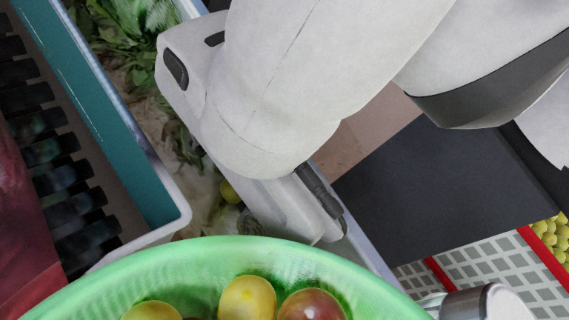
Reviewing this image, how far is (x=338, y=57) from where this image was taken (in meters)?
0.14

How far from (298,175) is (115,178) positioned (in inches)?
10.99

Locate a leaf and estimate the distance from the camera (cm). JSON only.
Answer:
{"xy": [99, 9], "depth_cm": 41.2}

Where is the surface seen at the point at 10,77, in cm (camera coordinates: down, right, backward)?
(-11.1, -36.8, -49.6)

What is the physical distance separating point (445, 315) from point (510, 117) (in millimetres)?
126

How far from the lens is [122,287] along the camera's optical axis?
0.746 feet

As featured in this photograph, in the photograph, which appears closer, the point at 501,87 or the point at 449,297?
the point at 501,87

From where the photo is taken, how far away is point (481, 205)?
14.42 inches

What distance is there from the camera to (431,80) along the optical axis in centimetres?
21.8

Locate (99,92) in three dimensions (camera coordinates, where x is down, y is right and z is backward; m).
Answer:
(-0.055, -0.151, -0.301)

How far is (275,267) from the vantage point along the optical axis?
0.850 feet

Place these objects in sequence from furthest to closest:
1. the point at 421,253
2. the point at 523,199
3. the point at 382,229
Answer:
the point at 382,229 → the point at 421,253 → the point at 523,199

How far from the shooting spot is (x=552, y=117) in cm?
29.9

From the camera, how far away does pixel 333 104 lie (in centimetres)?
16.9

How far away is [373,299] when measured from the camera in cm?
23.9

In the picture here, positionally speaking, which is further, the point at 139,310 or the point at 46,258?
the point at 46,258

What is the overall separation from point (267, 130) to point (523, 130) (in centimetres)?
24.0

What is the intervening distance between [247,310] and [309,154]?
0.347 ft
